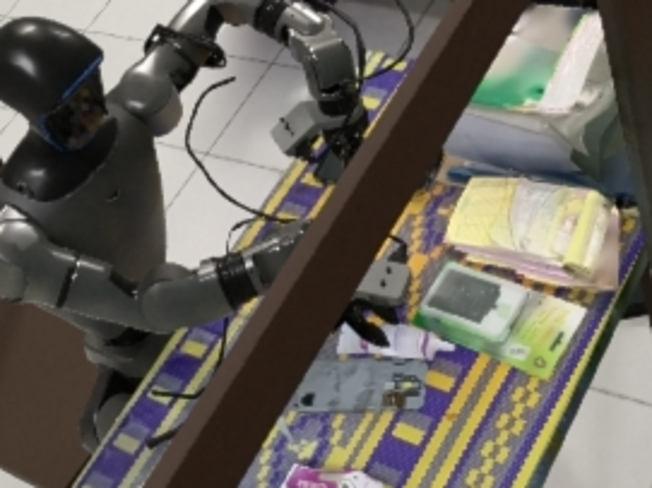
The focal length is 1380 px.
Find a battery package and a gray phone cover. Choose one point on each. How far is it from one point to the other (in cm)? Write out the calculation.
Battery package: at (508, 313), depth ~ 165.5 cm
Gray phone cover: at (318, 390), depth ~ 168.4 cm
Difference in the image plane ~ 24.6 cm
Depth difference = 168.4 - 165.5 = 2.9 cm
Distance = sqrt(difference in the image plane**2 + depth difference**2) = sqrt(24.6**2 + 2.9**2) = 24.8 cm
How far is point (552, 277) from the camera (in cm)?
167.2
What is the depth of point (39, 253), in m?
1.554
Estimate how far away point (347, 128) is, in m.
1.687
